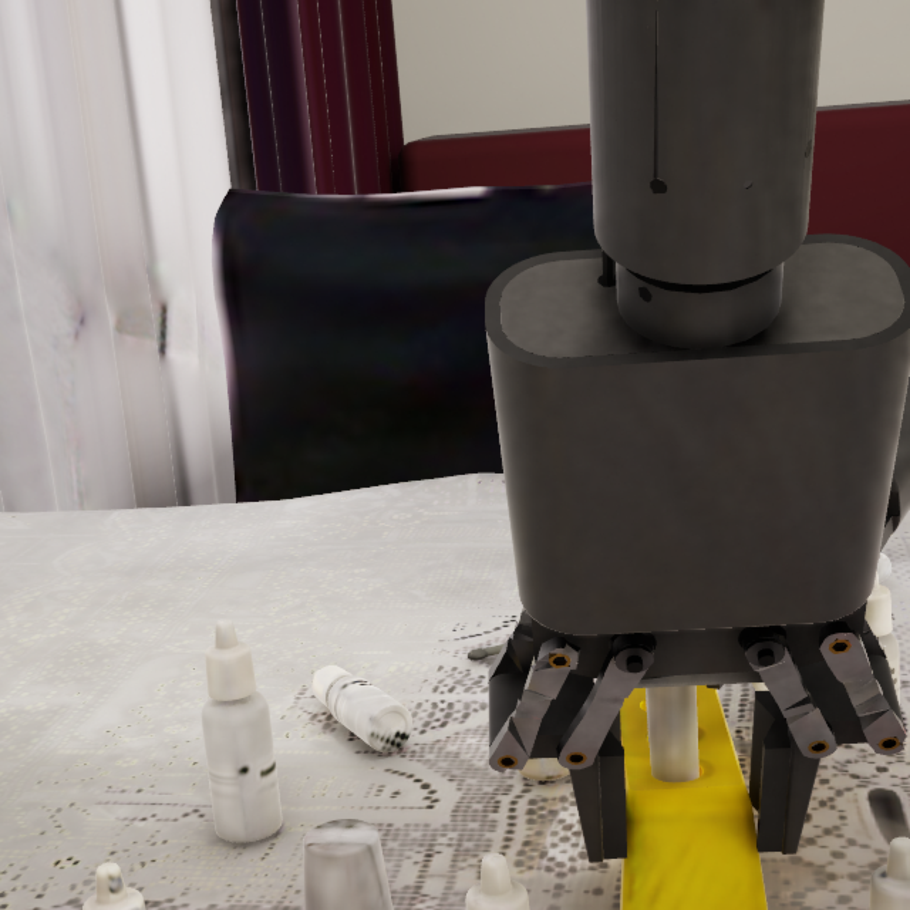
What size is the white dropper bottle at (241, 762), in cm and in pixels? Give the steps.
Real span ≈ 5.6 cm
Edges: (233, 699), (251, 841)
Span in pixels = √((251 − 233)² + (841 − 699)²) = 143 px
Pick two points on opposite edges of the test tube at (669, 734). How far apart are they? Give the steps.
Real span ≈ 1.6 cm
Edges: (648, 735), (697, 733)
Span in pixels = √((697 − 648)² + (735 − 733)²) = 49 px
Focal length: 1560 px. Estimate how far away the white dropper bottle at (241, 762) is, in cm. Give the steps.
Depth = focal length × real span ÷ span in pixels = 1560 × 5.6 ÷ 143 = 61.1 cm
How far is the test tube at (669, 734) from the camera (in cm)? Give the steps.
Depth = focal length × real span ÷ span in pixels = 1560 × 1.6 ÷ 49 = 50.9 cm
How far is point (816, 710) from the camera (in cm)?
43.7
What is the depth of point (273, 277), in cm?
118.5
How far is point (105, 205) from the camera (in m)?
1.909
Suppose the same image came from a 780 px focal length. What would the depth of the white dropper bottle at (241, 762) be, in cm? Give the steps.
Depth = focal length × real span ÷ span in pixels = 780 × 5.6 ÷ 143 = 30.5 cm
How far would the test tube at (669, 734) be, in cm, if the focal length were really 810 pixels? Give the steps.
Depth = focal length × real span ÷ span in pixels = 810 × 1.6 ÷ 49 = 26.4 cm
